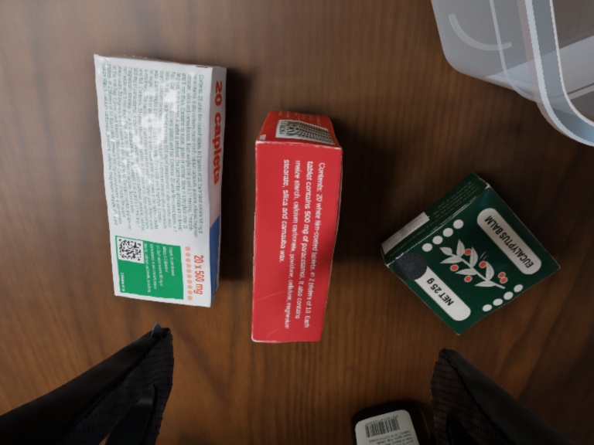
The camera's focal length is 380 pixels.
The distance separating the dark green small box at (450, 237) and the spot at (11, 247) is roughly 9.7 in.
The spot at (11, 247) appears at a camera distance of 8.9 in.
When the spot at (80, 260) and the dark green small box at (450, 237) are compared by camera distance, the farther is the spot at (80, 260).
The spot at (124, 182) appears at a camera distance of 7.0 in.
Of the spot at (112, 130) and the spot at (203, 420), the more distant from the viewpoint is the spot at (203, 420).
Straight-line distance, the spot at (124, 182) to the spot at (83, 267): 3.4 in.
